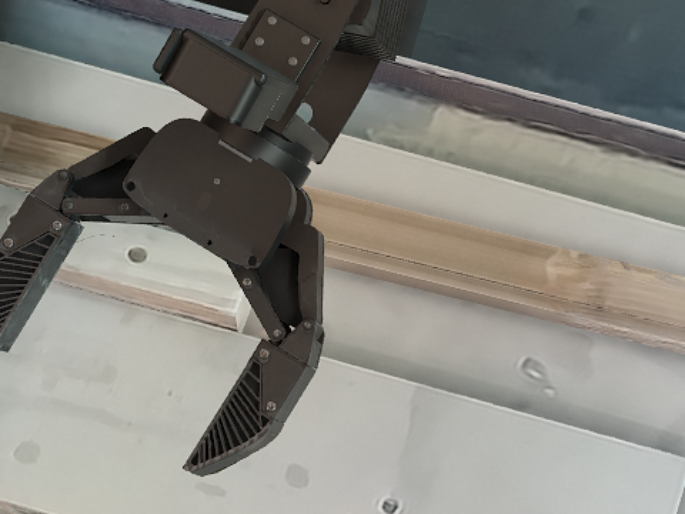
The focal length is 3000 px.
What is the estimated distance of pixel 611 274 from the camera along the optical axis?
161.5 centimetres

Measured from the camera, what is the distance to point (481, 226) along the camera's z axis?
1.648 metres

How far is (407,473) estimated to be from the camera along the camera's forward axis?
1.577m

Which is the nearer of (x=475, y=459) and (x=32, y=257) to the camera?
(x=32, y=257)

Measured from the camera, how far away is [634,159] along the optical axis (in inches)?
66.17

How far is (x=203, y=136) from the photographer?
4.506 ft

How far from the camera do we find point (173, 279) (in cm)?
160.1

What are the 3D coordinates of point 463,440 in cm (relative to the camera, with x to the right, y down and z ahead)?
(6.4, 9.7, 158.3)

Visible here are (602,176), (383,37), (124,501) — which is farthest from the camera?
(602,176)

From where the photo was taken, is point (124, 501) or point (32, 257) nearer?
point (32, 257)

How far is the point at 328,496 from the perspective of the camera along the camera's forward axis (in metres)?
1.574

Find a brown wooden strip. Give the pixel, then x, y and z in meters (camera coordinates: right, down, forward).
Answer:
(445, 270), at (0.056, 0.007, 1.621)

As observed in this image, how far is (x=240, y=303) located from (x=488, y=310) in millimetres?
137

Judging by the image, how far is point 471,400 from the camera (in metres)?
1.592

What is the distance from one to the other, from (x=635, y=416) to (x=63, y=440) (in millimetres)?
305

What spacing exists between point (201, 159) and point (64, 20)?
0.374 metres

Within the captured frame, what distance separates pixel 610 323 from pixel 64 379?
11.53 inches

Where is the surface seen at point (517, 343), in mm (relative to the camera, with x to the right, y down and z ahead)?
(94, 47, 1622)
